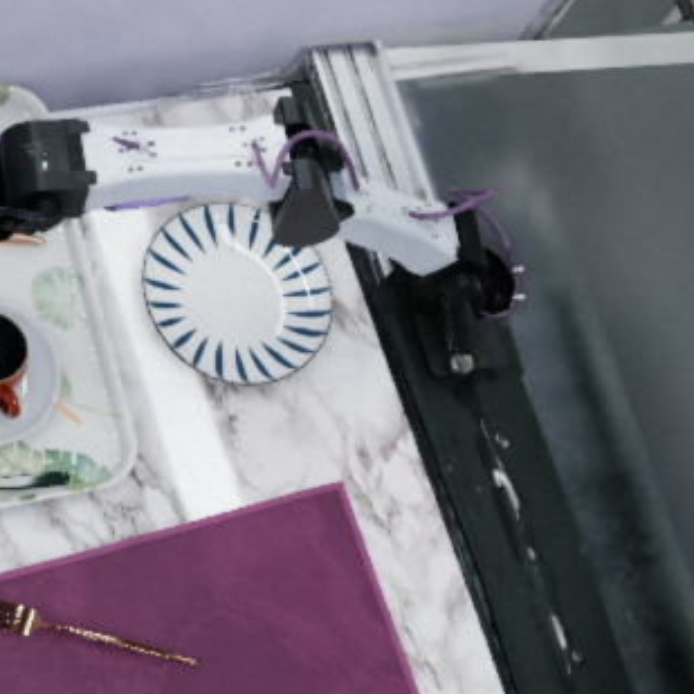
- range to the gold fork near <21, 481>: 5.6 feet
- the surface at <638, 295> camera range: 6.6 feet
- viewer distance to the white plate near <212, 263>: 6.1 feet
